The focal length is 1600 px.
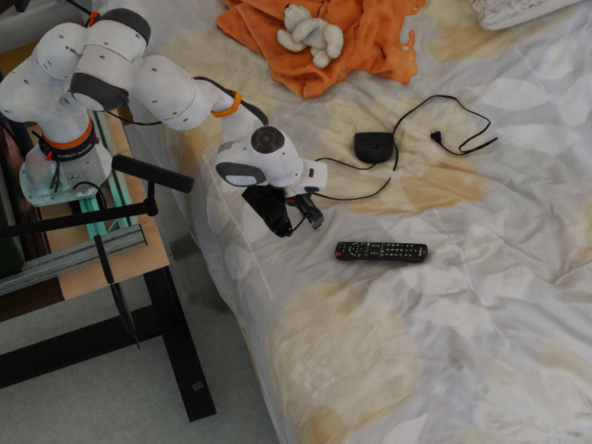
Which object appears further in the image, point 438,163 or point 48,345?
point 48,345

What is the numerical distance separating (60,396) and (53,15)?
1369 mm

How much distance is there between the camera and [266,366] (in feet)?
11.920

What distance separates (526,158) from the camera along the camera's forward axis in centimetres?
373.9

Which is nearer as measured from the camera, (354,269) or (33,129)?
(354,269)

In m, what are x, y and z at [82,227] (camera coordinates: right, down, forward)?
(-0.499, 0.013, 3.742)

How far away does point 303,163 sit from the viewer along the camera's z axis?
137.87 inches

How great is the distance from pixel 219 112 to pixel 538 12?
3.100 feet

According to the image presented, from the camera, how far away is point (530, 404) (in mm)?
3325

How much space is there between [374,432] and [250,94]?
1004 millimetres

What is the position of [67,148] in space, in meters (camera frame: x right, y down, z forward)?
(-0.520, -0.166, 3.647)

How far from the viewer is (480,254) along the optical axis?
140.56 inches

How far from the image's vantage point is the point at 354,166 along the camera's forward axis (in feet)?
12.384

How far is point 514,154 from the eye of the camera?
374.9cm

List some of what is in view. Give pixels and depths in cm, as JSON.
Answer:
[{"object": "black power cord", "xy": [435, 138], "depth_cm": 379.1}, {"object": "black remote", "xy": [369, 253], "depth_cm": 359.2}, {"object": "white stuffed toy", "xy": [320, 33], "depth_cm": 392.2}]

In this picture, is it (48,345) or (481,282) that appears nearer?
(481,282)

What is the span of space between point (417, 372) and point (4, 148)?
1.180 meters

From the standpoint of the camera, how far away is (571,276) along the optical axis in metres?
3.486
